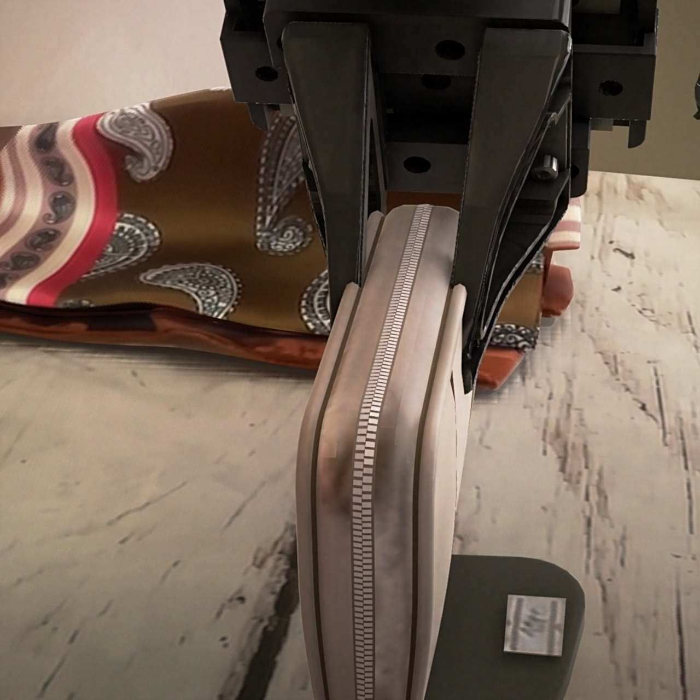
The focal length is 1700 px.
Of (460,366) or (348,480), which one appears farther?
(460,366)

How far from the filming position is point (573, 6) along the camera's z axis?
0.387 m

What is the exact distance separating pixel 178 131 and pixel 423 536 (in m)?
0.431

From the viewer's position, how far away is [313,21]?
37.8 cm

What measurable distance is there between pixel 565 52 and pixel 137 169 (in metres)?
0.381

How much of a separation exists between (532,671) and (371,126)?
5.11 inches

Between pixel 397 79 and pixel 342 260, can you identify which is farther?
pixel 397 79

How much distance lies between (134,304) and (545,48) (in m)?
0.333

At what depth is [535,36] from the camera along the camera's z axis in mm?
368

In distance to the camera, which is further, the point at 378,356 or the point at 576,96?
the point at 576,96

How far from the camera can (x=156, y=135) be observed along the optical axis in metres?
0.720

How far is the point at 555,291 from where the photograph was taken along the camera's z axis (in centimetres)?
66.7

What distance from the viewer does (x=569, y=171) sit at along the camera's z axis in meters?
0.405

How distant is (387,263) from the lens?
0.366m

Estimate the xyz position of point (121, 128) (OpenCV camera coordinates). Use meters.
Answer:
(-0.099, -0.096, 0.738)

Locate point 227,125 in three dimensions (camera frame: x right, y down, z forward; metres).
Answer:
(-0.051, -0.093, 0.706)

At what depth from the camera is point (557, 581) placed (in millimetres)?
419
